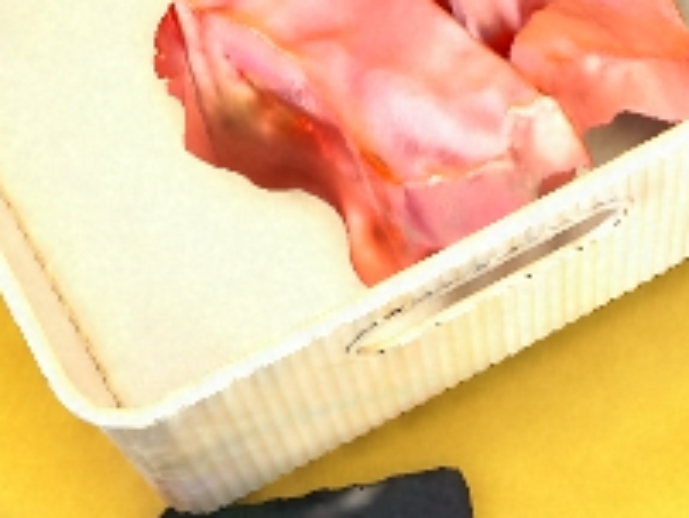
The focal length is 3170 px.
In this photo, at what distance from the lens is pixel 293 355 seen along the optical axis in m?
1.037

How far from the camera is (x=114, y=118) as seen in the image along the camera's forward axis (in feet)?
3.969

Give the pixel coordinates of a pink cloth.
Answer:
[385, 25]

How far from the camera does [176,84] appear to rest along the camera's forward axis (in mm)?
1194

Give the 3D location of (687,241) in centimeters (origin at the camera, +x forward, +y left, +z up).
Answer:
(115.7, -12.4, 0.6)

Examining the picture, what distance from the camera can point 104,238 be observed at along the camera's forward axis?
1199mm

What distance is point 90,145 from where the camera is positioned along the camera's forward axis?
47.57 inches

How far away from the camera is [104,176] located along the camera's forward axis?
47.40 inches

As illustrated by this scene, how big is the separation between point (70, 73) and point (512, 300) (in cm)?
21.7

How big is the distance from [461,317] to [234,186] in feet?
0.454

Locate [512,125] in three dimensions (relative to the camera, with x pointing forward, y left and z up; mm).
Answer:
(1114, -59, 47)

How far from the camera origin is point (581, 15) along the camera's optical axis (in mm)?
1157

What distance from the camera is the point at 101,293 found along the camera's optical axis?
119.5 centimetres
